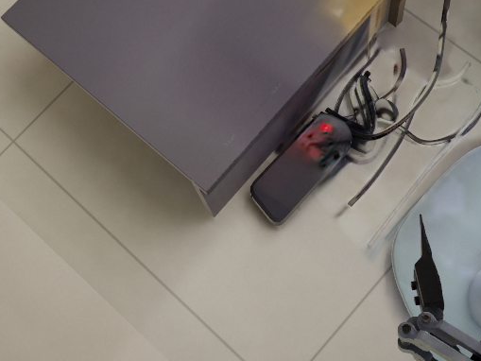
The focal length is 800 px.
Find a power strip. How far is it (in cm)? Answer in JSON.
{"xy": [330, 146], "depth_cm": 124.8}
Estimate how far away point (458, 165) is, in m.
1.212
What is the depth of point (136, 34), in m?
1.182
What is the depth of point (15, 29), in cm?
120.7
